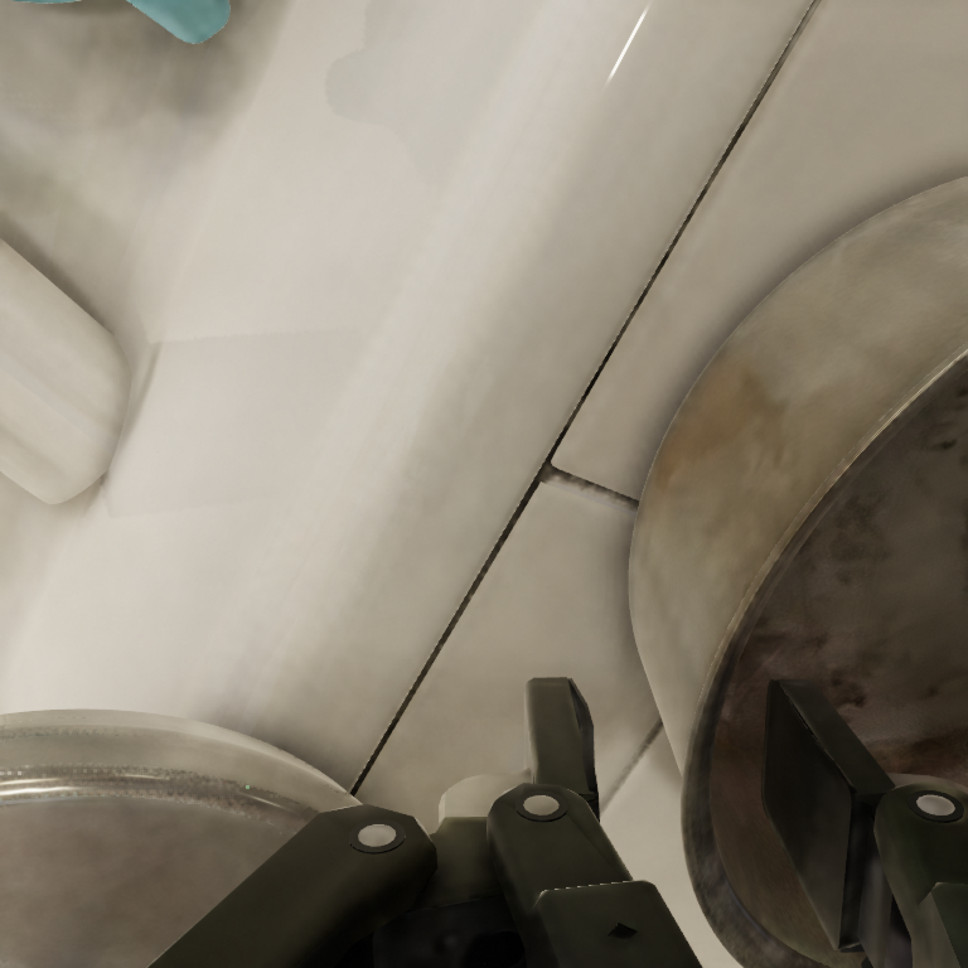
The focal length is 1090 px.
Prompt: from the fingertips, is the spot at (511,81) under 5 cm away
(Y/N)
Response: N

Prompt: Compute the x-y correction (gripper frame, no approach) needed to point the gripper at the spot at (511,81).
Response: The gripper should go 2 cm to the left and 10 cm up.

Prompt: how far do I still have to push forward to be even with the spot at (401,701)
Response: Looks like 4 cm.

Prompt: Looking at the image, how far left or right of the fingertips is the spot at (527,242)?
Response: About 2 cm to the left.

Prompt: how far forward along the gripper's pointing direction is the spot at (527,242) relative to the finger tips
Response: Approx. 2 cm.

